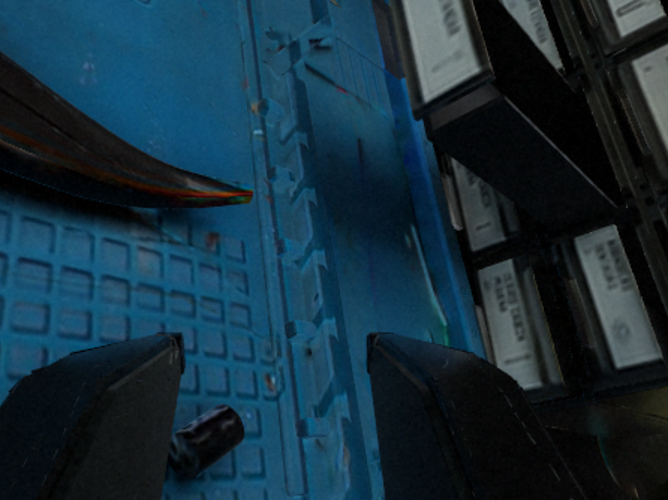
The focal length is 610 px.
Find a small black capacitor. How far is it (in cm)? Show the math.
Location: (223, 425)
Edge pixels: (170, 464), (240, 418)
Apparent size = √((240 - 170)² + (464 - 418)²) = 84 px
Physical size ≈ 1.5 cm
Depth = focal length · physical size / apparent size = 610 · 1.5 / 84 = 10.9 cm
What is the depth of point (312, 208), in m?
0.17
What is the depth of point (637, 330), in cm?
17.7
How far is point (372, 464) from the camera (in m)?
0.15
